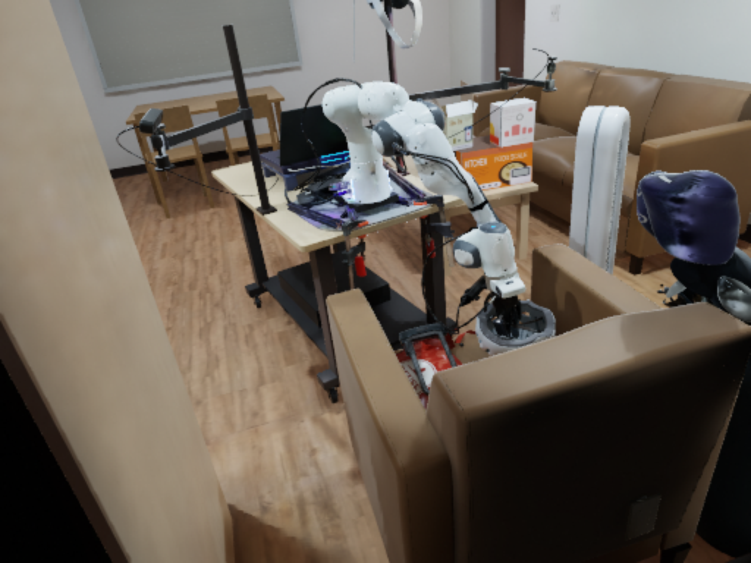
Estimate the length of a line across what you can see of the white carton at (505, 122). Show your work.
Physical size ≈ 23.0 cm
Opposite edges: (489, 122), (535, 122)
Size in the image = 535 - 489 = 46 px
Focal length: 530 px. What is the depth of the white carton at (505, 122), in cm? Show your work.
Distance = focal length × physical size / size in the image = 530 × 23.0 / 46 = 265.0 cm
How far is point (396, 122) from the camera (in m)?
1.456
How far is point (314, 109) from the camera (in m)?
2.033
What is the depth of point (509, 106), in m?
2.649
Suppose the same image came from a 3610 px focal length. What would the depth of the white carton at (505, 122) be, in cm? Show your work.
Distance = focal length × physical size / size in the image = 3610 × 23.0 / 46 = 1805.0 cm
